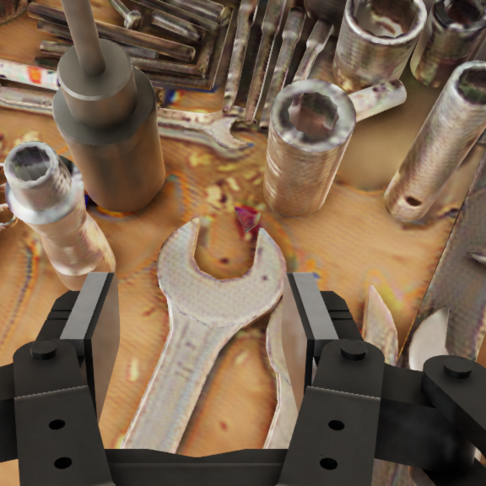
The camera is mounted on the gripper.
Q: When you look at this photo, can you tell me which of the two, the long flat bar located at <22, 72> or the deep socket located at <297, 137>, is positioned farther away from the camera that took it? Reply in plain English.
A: Of the two, the long flat bar located at <22, 72> and the deep socket located at <297, 137>, the farther is the long flat bar.
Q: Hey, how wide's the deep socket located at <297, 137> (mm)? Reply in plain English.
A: For the deep socket located at <297, 137>, the width is 29 millimeters.
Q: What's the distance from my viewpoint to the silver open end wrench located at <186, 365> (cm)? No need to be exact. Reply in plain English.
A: From the lens, the silver open end wrench located at <186, 365> is about 26 centimeters away.
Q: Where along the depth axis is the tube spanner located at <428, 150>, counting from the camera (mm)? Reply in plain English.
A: The tube spanner located at <428, 150> lies at roughly 236 millimeters from the camera.
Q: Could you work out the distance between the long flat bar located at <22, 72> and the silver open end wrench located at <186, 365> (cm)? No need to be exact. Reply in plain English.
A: Going straight from the long flat bar located at <22, 72> to the silver open end wrench located at <186, 365> covers 16 centimeters.
